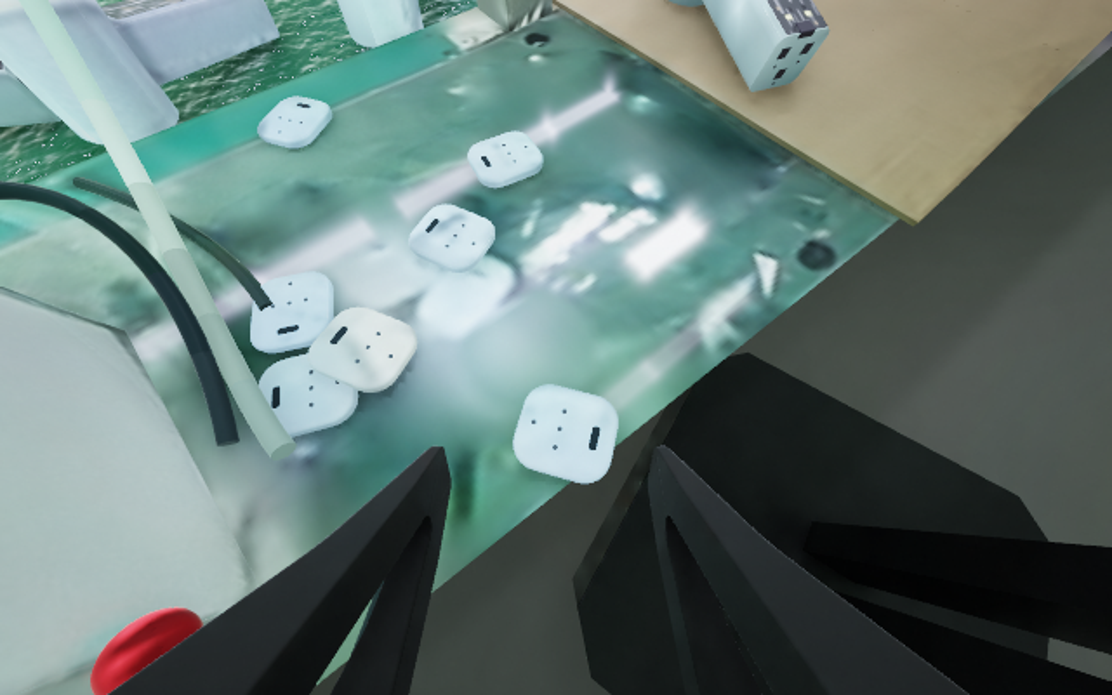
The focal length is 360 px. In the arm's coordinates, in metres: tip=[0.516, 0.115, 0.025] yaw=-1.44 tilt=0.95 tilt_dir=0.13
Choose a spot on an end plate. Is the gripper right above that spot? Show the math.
End plate: pixel (588, 428)
Where the gripper would land: (551, 474)
Error right in the image ≈ 0.013 m
Error up in the image ≈ 0.016 m
Image right, in the arm's axes = (cos(yaw), sin(yaw)) = (cos(-1.44), sin(-1.44)) = (0.130, -0.991)
Image up, in the arm's axes = (-sin(yaw), cos(yaw)) = (0.991, 0.130)
Move = error right × image right + error up × image up = 0.013 × (0.130, -0.991) + 0.016 × (0.991, 0.130) = (0.018, -0.011) m
Target = tip + move = (0.516, 0.115) + (0.018, -0.011) = (0.534, 0.104) m
Distance to move = √(0.018² + (-0.011)²) = 0.021 m
Lined up (within 0.02 m)? 0.021 ≥ 0.02, so no
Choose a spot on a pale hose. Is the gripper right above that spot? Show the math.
Pale hose: pixel (240, 376)
Where the gripper would land: (551, 474)
Error right in the image ≈ -0.116 m
Error up in the image ≈ 0.034 m
Image right, in the arm's axes = (cos(yaw), sin(yaw)) = (cos(-1.44), sin(-1.44)) = (0.130, -0.991)
Image up, in the arm's axes = (-sin(yaw), cos(yaw)) = (0.991, 0.130)
Move = error right × image right + error up × image up = -0.116 × (0.130, -0.991) + 0.034 × (0.991, 0.130) = (0.019, 0.119) m
Target = tip + move = (0.516, 0.115) + (0.019, 0.119) = (0.535, 0.234) m
Distance to move = √(0.019² + 0.119²) = 0.121 m
Lined up (within 0.02 m)? 0.121 ≥ 0.02, so no
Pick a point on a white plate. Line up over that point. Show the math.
White plate: pixel (297, 115)
Where the gripper would land: (551, 474)
Error right in the image ≈ -0.143 m
Error up in the image ≈ 0.191 m
Image right, in the arm's axes = (cos(yaw), sin(yaw)) = (cos(-1.44), sin(-1.44)) = (0.130, -0.991)
Image up, in the arm's axes = (-sin(yaw), cos(yaw)) = (0.991, 0.130)
Move = error right × image right + error up × image up = -0.143 × (0.130, -0.991) + 0.191 × (0.991, 0.130) = (0.171, 0.167) m
Target = tip + move = (0.516, 0.115) + (0.171, 0.167) = (0.687, 0.282) m
Distance to move = √(0.171² + 0.167²) = 0.239 m
Lined up before the move (within 0.02 m)? 0.239 ≥ 0.02, so no
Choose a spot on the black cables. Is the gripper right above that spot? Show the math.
Black cables: pixel (211, 393)
Where the gripper would land: (551, 474)
Error right in the image ≈ -0.123 m
Error up in the image ≈ 0.027 m
Image right, in the arm's axes = (cos(yaw), sin(yaw)) = (cos(-1.44), sin(-1.44)) = (0.130, -0.991)
Image up, in the arm's axes = (-sin(yaw), cos(yaw)) = (0.991, 0.130)
Move = error right × image right + error up × image up = -0.123 × (0.130, -0.991) + 0.027 × (0.991, 0.130) = (0.011, 0.125) m
Target = tip + move = (0.516, 0.115) + (0.011, 0.125) = (0.527, 0.240) m
Distance to move = √(0.011² + 0.125²) = 0.125 m
Lined up (within 0.02 m)? 0.125 ≥ 0.02, so no
